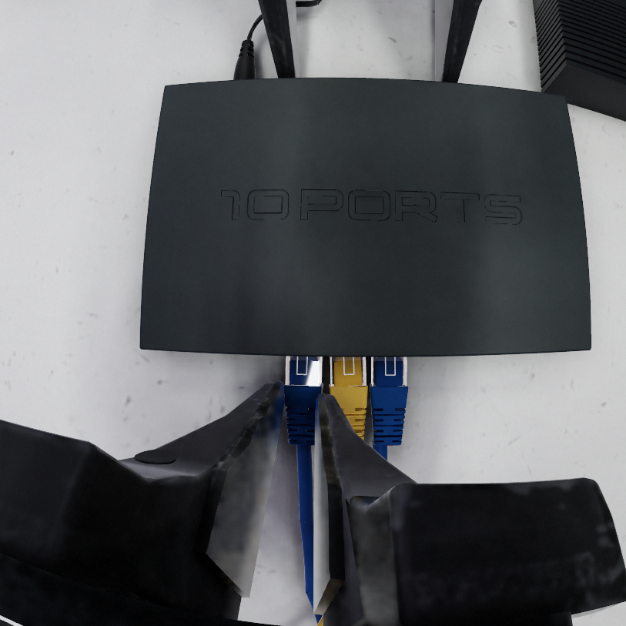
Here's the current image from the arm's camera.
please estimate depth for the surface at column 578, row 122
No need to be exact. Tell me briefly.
Approximately 17 cm.
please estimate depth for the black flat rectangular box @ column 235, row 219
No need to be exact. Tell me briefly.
Approximately 15 cm.
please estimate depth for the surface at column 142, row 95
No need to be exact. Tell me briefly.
Approximately 18 cm.
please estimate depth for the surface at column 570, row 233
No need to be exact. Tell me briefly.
Approximately 14 cm.
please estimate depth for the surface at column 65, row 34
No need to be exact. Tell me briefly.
Approximately 18 cm.
